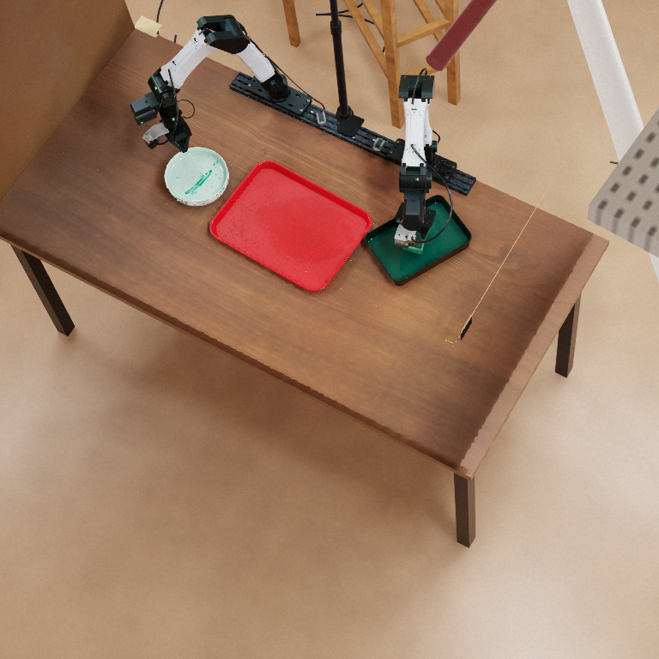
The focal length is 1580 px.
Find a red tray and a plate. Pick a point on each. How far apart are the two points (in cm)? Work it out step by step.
Red tray: pixel (317, 240), depth ≈ 452.5 cm
Plate: pixel (182, 173), depth ≈ 462.3 cm
Offset in the image plane ≈ 44.9 cm
Depth offset = 462.3 − 452.5 = 9.8 cm
Total distance = √(offset in the image plane² + depth offset²) = √(44.9² + 9.8²) = 46.0 cm
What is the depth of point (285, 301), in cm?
444.7
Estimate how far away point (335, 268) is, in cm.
448.1
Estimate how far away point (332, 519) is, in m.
4.959
